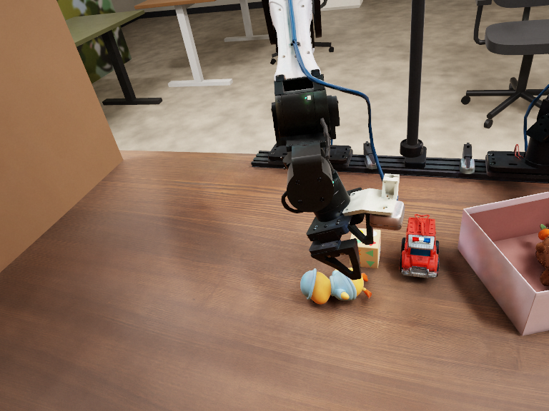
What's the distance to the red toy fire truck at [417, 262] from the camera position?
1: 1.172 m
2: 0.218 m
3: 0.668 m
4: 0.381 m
3: 0.668 m
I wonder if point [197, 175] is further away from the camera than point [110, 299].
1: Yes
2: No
1: Yes
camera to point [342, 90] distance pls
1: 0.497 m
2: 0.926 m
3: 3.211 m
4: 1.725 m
1: 0.497 m
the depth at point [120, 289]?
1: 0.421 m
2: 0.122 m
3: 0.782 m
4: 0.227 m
3: 0.782 m
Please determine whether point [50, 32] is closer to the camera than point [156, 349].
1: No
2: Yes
1: No
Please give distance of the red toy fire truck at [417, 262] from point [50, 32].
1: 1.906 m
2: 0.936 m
2: 0.936 m
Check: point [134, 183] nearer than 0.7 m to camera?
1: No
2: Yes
1: No
